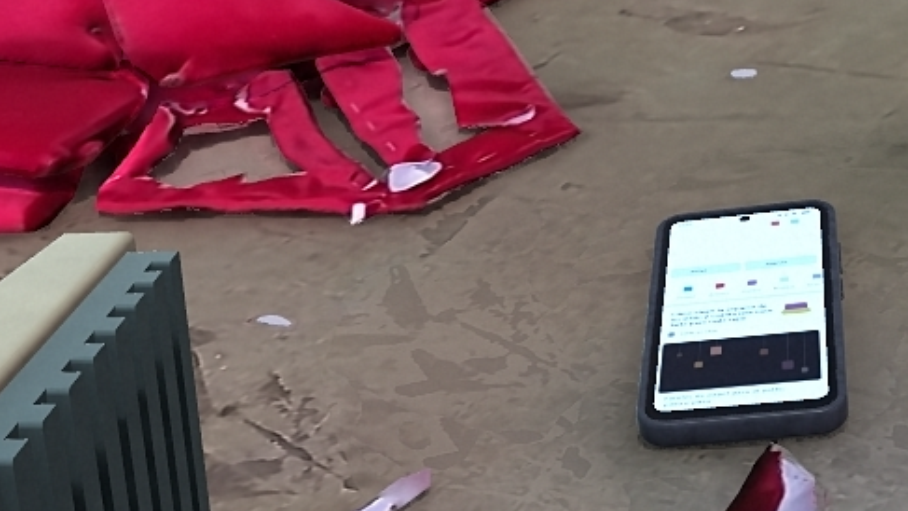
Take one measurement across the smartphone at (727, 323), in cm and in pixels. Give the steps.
Real span ≈ 8.1 cm
Endpoints: (645, 329), (842, 316)
Span in the image = √((842 − 645)² + (329 − 316)²) = 197 px
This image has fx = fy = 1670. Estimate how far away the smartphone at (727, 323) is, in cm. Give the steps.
Depth = focal length × real span ÷ span in the image = 1670 × 8.1 ÷ 197 = 68.7 cm
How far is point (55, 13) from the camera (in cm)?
103.4
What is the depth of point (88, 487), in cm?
7.8
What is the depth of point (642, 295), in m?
0.746
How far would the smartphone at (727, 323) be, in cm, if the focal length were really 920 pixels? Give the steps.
Depth = focal length × real span ÷ span in the image = 920 × 8.1 ÷ 197 = 37.8 cm
